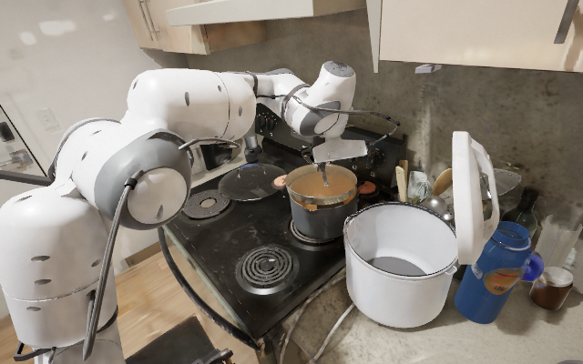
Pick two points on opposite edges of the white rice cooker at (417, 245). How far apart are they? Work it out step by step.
Physical size ≈ 42.3 cm
Opposite edges: (351, 299), (495, 184)
Size in pixels = √((495 − 351)² + (299 − 184)²) = 184 px
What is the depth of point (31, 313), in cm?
32.5
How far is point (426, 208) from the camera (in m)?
0.77
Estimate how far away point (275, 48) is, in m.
1.25
